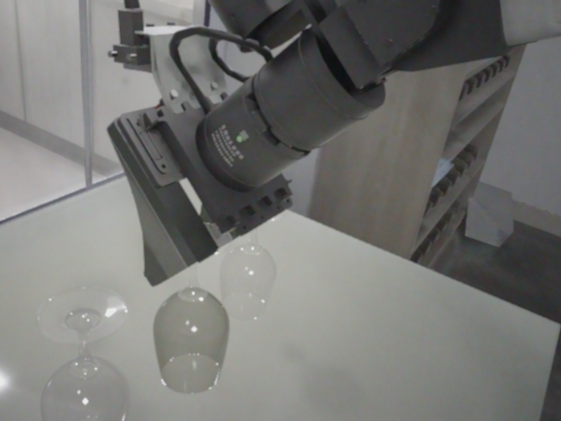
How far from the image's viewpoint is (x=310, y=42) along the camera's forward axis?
0.276m

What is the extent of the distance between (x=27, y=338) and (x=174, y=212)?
9.47 inches

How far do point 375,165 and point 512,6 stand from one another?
1.296m

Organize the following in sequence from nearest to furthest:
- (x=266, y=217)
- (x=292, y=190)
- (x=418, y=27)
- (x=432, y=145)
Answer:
(x=418, y=27) → (x=266, y=217) → (x=432, y=145) → (x=292, y=190)

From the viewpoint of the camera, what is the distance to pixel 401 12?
0.224 meters

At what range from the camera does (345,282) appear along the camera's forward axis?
62.0cm

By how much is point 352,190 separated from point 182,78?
125.0cm

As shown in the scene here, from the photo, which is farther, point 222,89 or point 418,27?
point 222,89

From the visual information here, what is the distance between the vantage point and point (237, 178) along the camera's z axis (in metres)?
0.332

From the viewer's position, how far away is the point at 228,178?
1.090 feet

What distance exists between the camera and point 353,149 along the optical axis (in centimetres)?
152.2

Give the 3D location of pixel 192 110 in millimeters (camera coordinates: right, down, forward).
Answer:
(-56, -63, 346)

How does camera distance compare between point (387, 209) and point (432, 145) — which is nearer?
point (432, 145)

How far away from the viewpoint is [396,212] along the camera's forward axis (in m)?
1.518

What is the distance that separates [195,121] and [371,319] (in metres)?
0.318

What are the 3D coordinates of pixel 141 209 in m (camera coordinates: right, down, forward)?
(-0.089, -0.001, 0.349)

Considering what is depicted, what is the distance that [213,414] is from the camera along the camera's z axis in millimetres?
435
